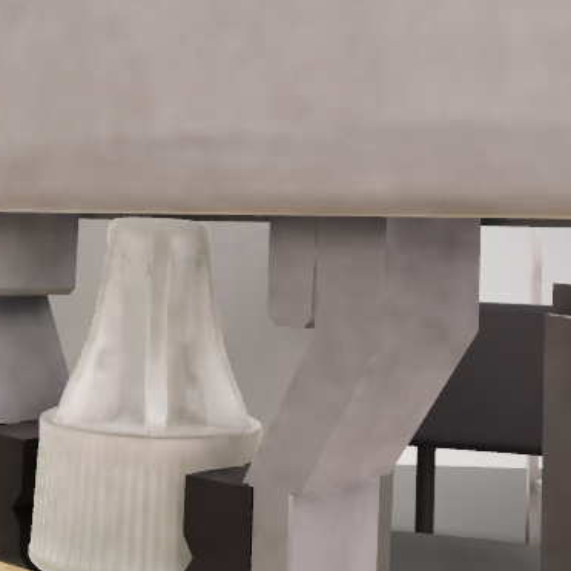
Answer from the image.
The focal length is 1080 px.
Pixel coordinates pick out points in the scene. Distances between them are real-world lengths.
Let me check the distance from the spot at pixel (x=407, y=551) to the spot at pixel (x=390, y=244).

The distance is about 58.5 in.

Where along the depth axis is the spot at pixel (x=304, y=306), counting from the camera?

Looks like 4.4 in.

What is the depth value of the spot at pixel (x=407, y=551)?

Estimated at 60.6 in.

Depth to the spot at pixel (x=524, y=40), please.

I'd say 3.5 in.

